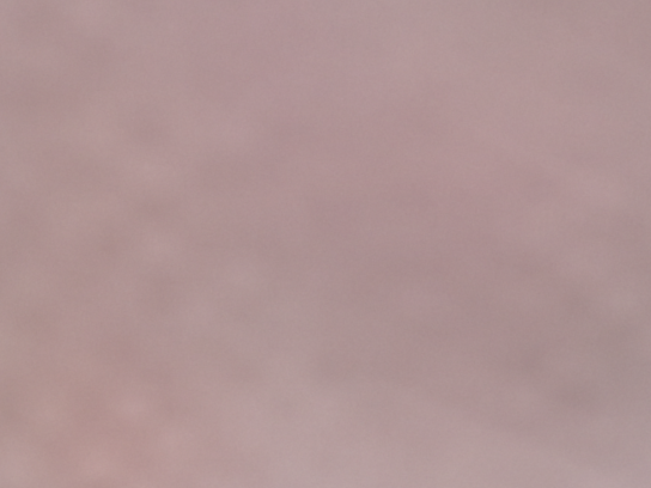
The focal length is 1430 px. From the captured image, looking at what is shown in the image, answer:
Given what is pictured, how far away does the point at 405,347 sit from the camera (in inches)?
2.42

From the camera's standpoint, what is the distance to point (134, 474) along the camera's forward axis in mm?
65

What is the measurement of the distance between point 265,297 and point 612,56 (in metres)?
0.017

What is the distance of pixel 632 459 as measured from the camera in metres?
0.065

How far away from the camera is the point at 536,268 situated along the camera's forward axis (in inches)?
2.34

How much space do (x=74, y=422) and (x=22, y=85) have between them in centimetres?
1.6

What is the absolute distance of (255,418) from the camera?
0.208 ft

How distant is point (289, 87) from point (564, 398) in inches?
0.76

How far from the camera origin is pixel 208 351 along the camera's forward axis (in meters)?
0.061

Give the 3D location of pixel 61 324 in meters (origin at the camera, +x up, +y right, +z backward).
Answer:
(-0.003, -0.011, -0.060)

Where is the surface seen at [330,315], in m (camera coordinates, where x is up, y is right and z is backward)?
(-0.003, 0.000, -0.061)

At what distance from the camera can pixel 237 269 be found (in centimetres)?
5.9

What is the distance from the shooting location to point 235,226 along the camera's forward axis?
5.8cm

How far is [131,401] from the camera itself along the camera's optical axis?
6.3cm

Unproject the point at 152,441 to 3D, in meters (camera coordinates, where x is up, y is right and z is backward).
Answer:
(-0.009, -0.008, -0.064)
